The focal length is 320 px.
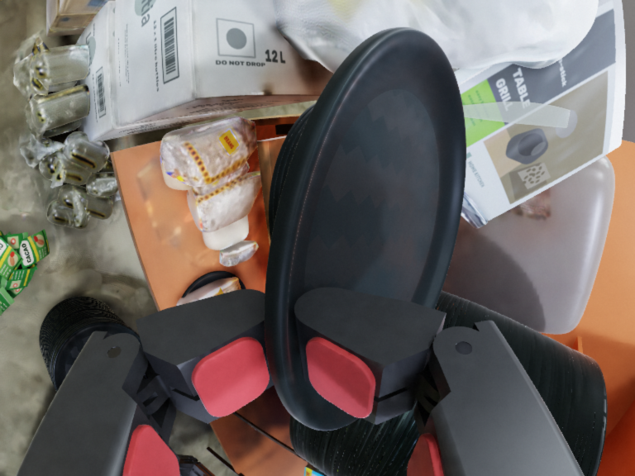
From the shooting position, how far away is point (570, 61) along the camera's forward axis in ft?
0.854

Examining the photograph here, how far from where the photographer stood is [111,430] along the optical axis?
0.222 ft

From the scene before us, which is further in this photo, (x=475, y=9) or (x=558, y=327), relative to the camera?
(x=558, y=327)

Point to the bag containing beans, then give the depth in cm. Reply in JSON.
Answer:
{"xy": [196, 162], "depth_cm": 58.5}

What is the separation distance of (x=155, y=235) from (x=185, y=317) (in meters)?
0.653

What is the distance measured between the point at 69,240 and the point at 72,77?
413 millimetres

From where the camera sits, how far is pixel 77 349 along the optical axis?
1.825 feet

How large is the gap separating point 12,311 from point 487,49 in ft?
3.489

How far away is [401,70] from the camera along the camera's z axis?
6.48 inches

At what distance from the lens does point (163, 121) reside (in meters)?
0.578

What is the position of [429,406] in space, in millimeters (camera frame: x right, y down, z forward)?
(40, 60, 99)

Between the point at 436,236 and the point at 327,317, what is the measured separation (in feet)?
0.709

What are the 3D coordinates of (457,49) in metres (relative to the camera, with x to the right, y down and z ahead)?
(0.159, -0.214, 0.299)

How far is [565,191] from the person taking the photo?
0.411m

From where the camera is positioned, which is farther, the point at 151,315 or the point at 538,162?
the point at 538,162

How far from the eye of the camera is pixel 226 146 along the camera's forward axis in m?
0.614

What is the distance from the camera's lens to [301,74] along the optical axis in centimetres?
48.0

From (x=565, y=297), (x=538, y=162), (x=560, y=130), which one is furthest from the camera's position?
(x=565, y=297)
